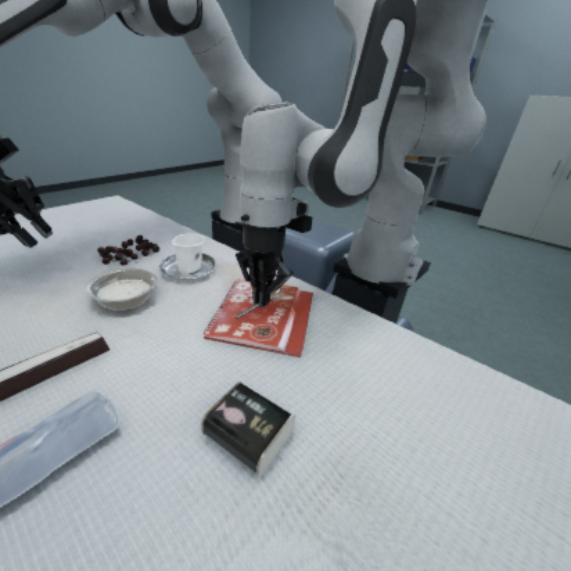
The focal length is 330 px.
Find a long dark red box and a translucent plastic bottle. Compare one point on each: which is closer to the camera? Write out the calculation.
Long dark red box: at (58, 356), depth ~ 50.2 cm
Translucent plastic bottle: at (94, 415), depth ~ 40.0 cm
Compare the depths: 40.0 < 50.2
Closer: translucent plastic bottle
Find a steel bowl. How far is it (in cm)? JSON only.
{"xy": [130, 304], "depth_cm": 64.7}
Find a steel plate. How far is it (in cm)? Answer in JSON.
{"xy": [204, 272], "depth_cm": 81.0}
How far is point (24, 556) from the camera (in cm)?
31.8
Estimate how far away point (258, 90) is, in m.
0.853
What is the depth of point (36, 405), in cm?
46.3
